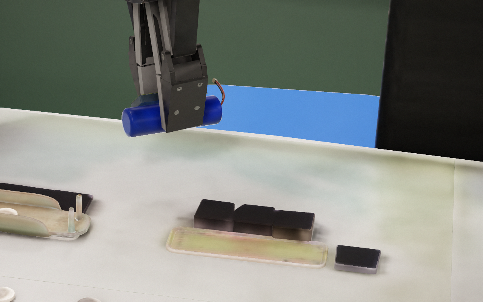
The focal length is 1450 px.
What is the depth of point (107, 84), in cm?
280.2
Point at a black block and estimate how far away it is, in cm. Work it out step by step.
Pixel: (254, 218)
Endpoints: (195, 212), (313, 228)
Span in the image = √((313 - 195)² + (228 - 212)²) = 119 px
Actual span ≈ 7.6 cm
Depth = focal length × actual span / span in the image = 1450 × 7.6 / 119 = 92.6 cm
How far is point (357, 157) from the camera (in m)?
1.030
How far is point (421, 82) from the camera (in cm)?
106.4
